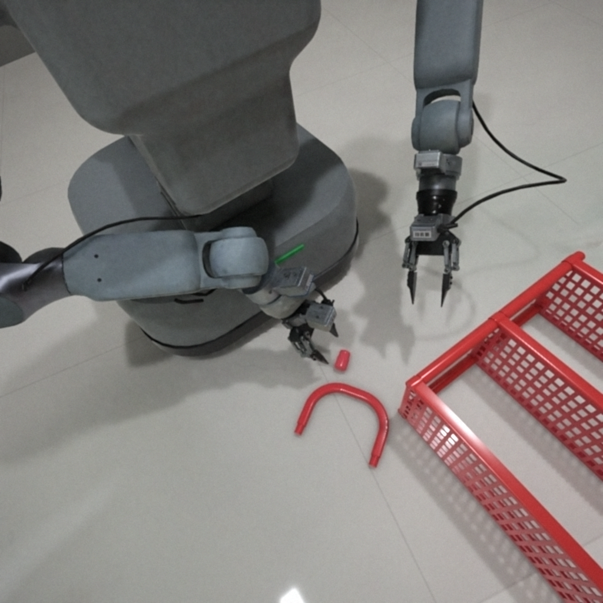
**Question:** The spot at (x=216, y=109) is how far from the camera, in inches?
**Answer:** 17.6

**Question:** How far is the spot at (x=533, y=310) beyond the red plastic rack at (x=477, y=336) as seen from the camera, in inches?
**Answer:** 7.1

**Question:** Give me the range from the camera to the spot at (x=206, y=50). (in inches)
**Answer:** 15.1

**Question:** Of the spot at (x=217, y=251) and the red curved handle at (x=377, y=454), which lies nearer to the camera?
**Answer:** spot at (x=217, y=251)

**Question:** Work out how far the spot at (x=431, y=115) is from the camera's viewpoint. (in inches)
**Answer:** 24.9

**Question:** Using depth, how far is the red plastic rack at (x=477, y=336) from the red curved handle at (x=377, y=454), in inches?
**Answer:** 11.3

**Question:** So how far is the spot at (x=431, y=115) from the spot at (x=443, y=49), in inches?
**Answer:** 3.8

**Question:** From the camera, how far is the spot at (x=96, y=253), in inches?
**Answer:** 21.4

